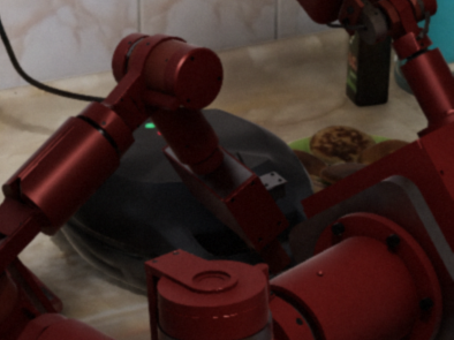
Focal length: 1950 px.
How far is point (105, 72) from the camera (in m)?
2.546
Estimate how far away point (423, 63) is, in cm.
175.9
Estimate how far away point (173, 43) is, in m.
1.840
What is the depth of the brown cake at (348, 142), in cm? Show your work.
Real size ≈ 8.4 cm
Edges: (310, 148), (374, 139)
Size in the image = √((374 - 310)² + (148 - 139)²) = 65 px
Distance from the camera = focal length · real size / size in the image = 1950 · 8.4 / 65 = 252.0 cm
